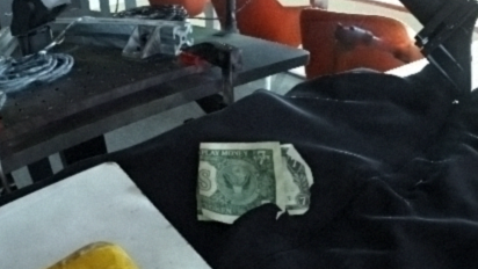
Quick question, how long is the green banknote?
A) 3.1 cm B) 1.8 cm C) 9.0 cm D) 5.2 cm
C
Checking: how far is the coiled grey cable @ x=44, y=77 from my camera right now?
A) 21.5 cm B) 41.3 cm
B
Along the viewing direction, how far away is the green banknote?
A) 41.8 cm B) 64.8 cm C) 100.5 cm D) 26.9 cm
D
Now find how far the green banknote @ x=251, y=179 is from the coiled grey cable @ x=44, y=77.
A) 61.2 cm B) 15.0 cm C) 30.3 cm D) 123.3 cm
C
